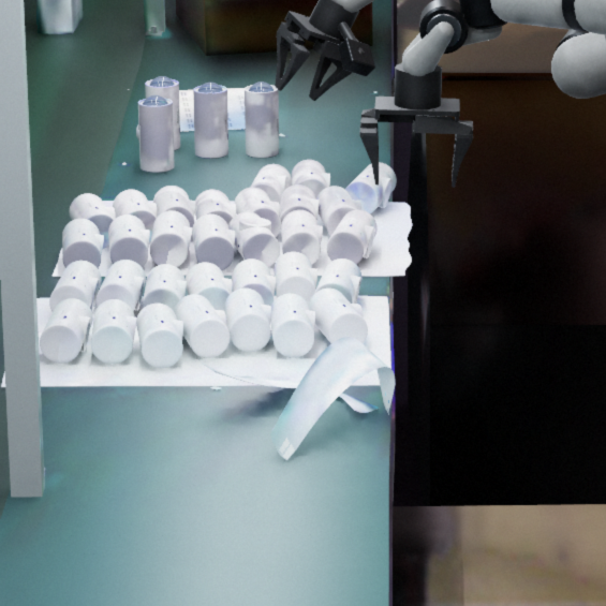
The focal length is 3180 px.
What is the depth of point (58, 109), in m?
4.754
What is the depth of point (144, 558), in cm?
314.9
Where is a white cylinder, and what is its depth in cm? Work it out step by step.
Position in the image: (176, 227)
Endpoints: (152, 235), (189, 241)
Apparent size = sqrt((189 - 152)**2 + (241 - 235)**2) = 37 px
Physical size ~ 4.8 cm
Distance from the camera = focal length * physical size / apparent size = 3180 * 4.8 / 37 = 412.5 cm
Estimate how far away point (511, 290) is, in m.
4.902
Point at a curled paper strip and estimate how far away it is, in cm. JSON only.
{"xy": [338, 371], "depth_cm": 345.9}
